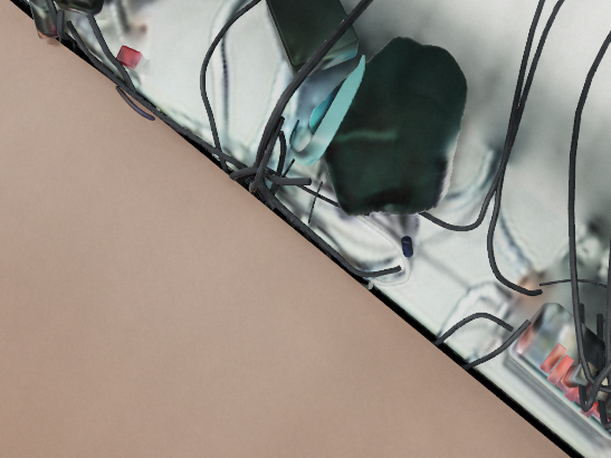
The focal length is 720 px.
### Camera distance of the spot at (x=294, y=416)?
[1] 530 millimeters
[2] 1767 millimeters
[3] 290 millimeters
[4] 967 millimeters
1

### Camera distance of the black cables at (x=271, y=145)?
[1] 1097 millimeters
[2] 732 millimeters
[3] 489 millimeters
3

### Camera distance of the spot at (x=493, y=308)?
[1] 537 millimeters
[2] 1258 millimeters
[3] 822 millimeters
1

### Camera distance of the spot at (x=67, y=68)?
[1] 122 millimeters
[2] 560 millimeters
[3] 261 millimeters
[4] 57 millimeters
2

